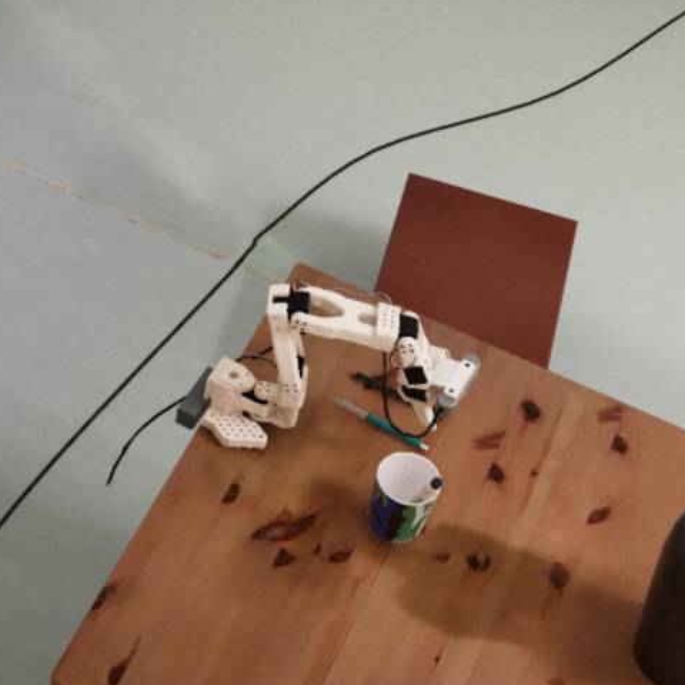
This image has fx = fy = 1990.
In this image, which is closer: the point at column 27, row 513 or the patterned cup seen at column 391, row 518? patterned cup seen at column 391, row 518
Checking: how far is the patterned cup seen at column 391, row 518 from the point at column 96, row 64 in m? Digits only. 1.90
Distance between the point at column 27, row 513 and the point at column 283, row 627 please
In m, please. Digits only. 1.04
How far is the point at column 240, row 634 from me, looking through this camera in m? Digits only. 2.39
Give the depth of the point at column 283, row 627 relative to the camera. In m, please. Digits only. 2.41
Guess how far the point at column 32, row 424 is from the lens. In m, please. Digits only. 3.47
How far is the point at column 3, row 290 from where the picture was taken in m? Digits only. 3.66
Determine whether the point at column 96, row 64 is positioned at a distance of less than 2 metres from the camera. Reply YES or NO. NO
